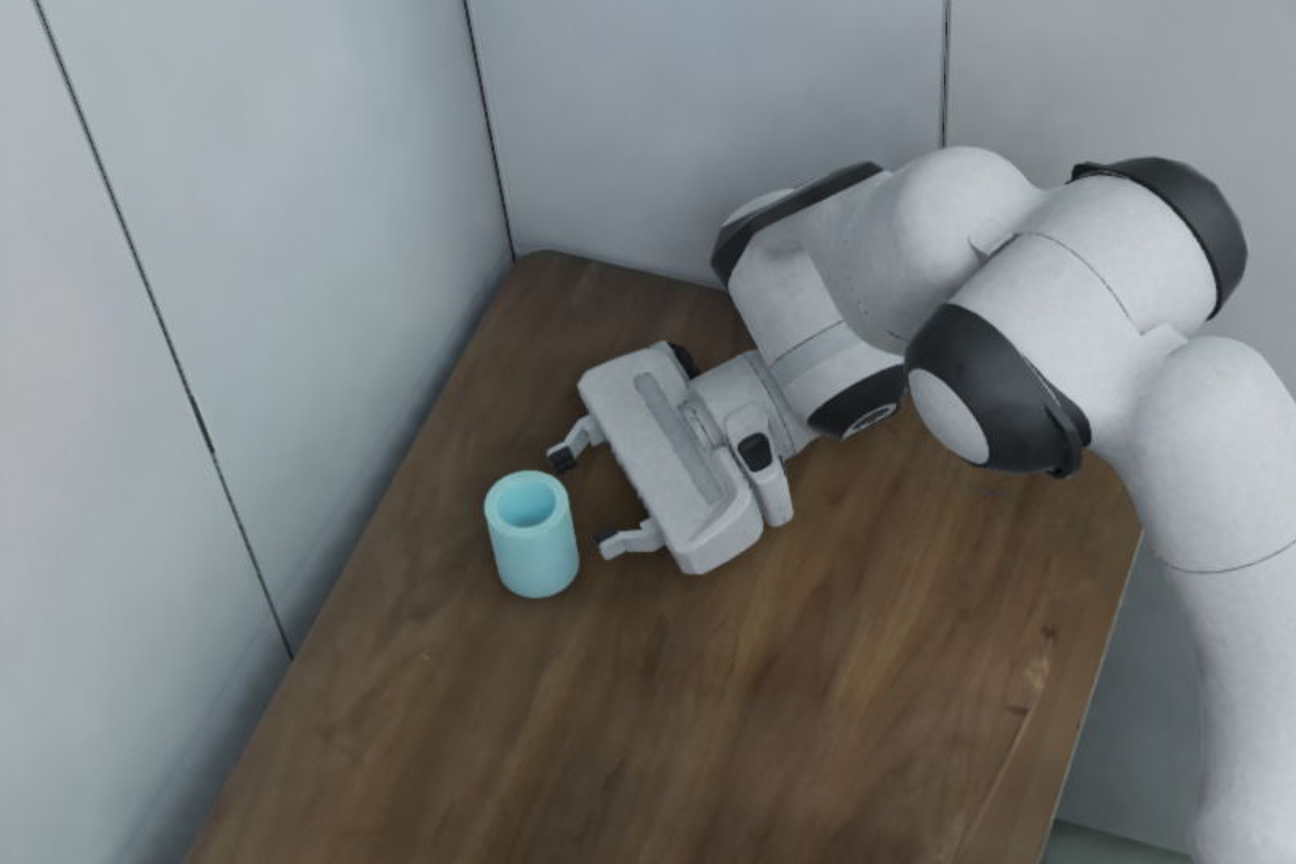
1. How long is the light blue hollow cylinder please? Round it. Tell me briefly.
The longest measurement of the light blue hollow cylinder is around 10 cm.
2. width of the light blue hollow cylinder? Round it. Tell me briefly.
The light blue hollow cylinder is roughly 6 cm across.
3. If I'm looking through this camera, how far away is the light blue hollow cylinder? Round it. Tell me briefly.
The light blue hollow cylinder has a depth from the camera of 173 cm.
